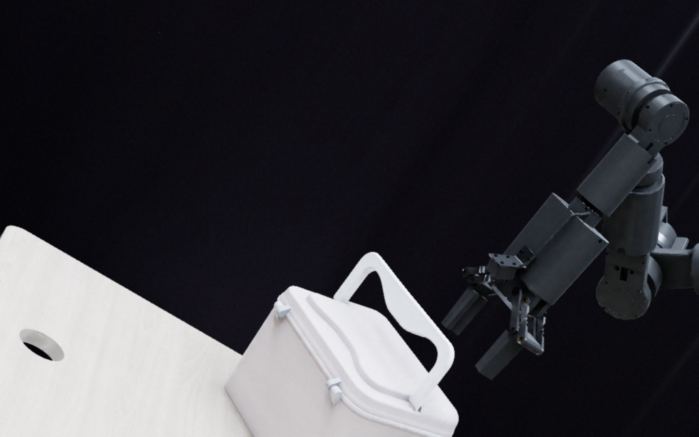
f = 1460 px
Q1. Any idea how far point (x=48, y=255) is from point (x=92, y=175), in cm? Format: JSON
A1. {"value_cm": 94}

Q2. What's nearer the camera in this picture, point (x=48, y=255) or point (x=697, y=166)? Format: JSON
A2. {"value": "point (x=48, y=255)"}

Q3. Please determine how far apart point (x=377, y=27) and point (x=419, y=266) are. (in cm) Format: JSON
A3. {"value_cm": 45}

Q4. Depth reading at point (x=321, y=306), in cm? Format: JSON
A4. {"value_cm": 160}

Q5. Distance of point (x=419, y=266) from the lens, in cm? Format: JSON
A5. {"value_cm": 269}

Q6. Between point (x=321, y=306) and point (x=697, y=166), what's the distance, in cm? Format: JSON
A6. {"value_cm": 130}

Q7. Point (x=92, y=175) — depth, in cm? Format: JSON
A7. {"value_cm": 261}

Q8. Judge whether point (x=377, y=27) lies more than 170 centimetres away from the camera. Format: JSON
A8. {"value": true}

